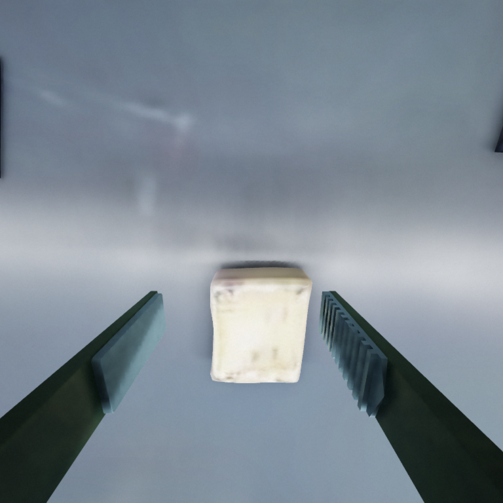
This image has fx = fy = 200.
**Question:** Gripper needs to face the cream block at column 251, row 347. What's the shift across and up/down? Answer in cm. A rough figure will do. Don't use digits.
**Answer:** Right by zero centimetres; down by five centimetres.

**Question:** Gripper needs to face point column 168, row 69. What's the shift across and up/down? Answer in cm. A rough figure will do. Don't use digits.
**Answer:** Left by five centimetres; up by fourteen centimetres.

**Question:** Gripper needs to face point column 122, row 223. What's the shift across and up/down? Answer in cm. A rough figure will do. Don't use digits.
**Answer:** Left by ten centimetres; up by four centimetres.

